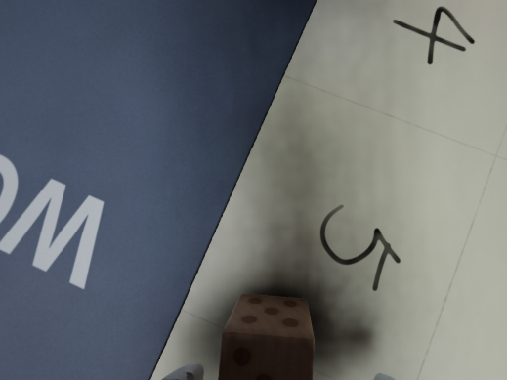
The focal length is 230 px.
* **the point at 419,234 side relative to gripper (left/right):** Right.
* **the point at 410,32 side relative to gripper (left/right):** Right.
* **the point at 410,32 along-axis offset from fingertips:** 0.7 inches.
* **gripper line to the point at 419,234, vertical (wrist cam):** Up 1.7 inches.
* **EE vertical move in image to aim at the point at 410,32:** Up.
